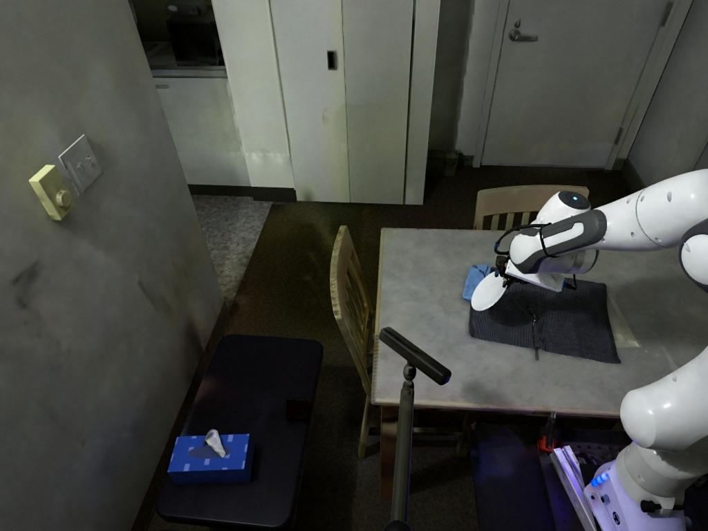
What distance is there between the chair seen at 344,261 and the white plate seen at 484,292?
0.46 m.
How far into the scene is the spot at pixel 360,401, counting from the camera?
2.07 m.
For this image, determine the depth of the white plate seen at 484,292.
1.36 m.
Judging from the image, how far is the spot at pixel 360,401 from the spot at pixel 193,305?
0.86 m.
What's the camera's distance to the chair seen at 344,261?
1.52 m.
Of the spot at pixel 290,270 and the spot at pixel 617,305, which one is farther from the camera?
The spot at pixel 290,270.
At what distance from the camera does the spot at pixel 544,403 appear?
1.21 m.
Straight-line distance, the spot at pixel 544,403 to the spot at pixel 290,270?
1.77 m.
